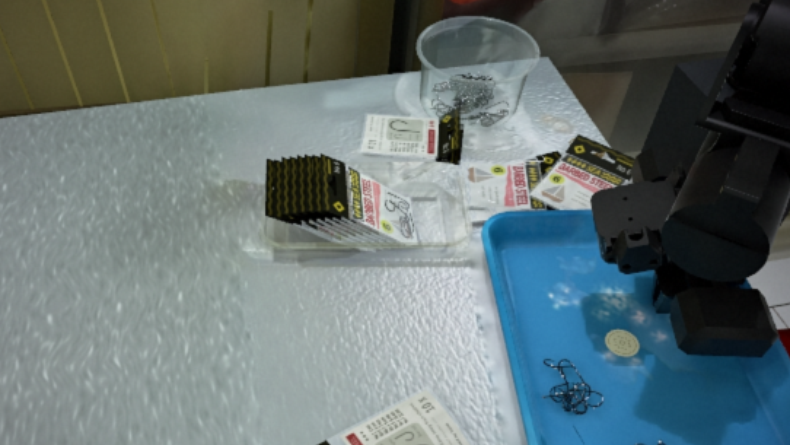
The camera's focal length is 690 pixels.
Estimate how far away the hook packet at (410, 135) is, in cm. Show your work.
True span ≈ 10.5 cm
Opposite edges: (361, 134), (460, 137)
Apparent span = √((460 - 361)² + (137 - 134)²) = 99 px
Depth = focal length × true span / apparent span = 690 × 10.5 / 99 = 73.2 cm
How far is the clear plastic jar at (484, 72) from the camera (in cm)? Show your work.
True span ≈ 11.3 cm
Opposite edges: (421, 72), (528, 72)
Apparent span = 528 - 421 = 107 px
Depth = focal length × true span / apparent span = 690 × 11.3 / 107 = 72.9 cm
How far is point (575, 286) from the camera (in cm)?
61.0
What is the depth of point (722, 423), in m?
0.523
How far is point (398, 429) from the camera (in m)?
0.514
